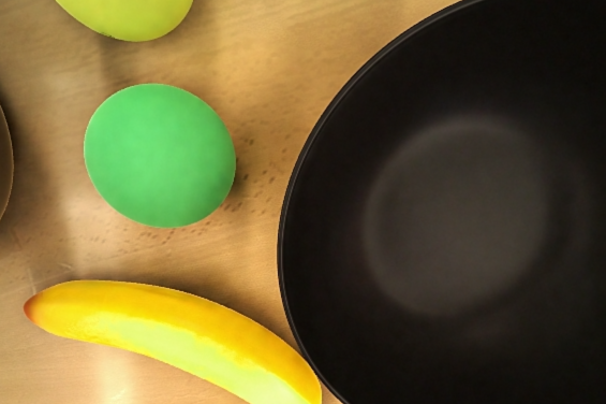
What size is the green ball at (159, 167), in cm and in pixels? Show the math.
True size ≈ 5.6 cm
Edge pixels: (159, 83), (159, 227)
Size in the image = 227 - 83 = 144 px
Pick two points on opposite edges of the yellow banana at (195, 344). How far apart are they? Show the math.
True size ≈ 15.2 cm
Edge pixels: (57, 284), (321, 400)
Size in the image = √((321 - 57)² + (400 - 284)²) = 288 px
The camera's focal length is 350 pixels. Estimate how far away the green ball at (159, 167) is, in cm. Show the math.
Distance from the camera = focal length · true size / size in the image = 350 · 5.6 / 144 = 13.6 cm
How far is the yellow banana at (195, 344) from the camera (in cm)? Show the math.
Distance from the camera = focal length · true size / size in the image = 350 · 15.2 / 288 = 18.5 cm
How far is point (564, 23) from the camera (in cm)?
11.7
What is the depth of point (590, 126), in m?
0.153
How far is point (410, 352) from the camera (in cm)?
18.4
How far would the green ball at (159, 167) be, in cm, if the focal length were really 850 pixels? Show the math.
Distance from the camera = focal length · true size / size in the image = 850 · 5.6 / 144 = 33.1 cm
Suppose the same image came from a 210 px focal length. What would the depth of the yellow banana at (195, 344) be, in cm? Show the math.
Distance from the camera = focal length · true size / size in the image = 210 · 15.2 / 288 = 11.1 cm
